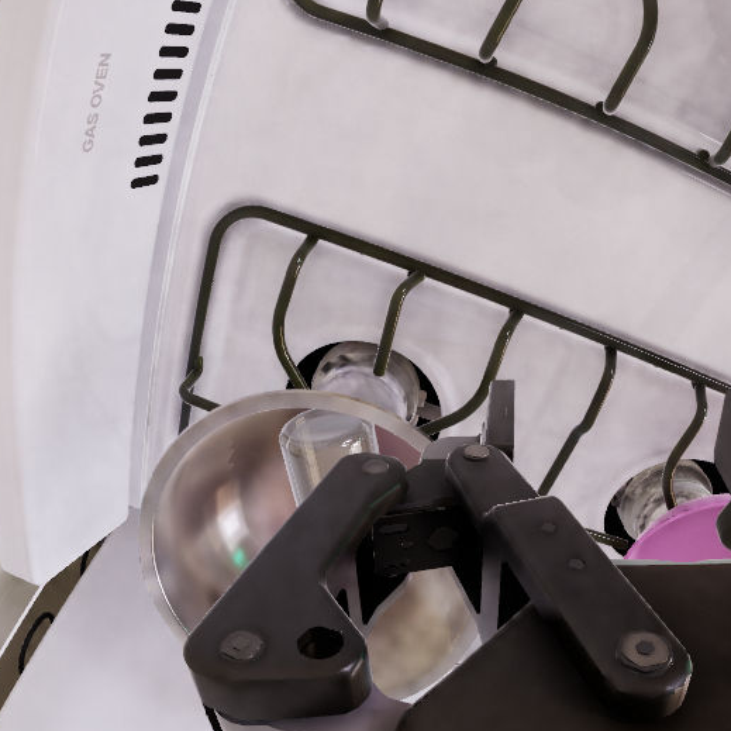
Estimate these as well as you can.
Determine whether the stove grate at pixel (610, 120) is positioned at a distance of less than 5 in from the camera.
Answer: No.
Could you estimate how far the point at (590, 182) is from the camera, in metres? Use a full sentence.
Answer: The camera is separated from the point at (590, 182) by 0.301 m.
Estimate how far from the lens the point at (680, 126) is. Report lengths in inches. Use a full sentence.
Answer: The point at (680, 126) lies at roughly 11.6 in from the camera.
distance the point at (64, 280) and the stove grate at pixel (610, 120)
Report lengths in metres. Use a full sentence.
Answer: From the point at (64, 280) to the stove grate at pixel (610, 120) it is 0.275 m.
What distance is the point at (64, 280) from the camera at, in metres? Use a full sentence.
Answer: The z-distance from the camera to the point at (64, 280) is 0.298 m.
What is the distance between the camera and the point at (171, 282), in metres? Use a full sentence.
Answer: The camera sees the point at (171, 282) at a depth of 0.376 m.
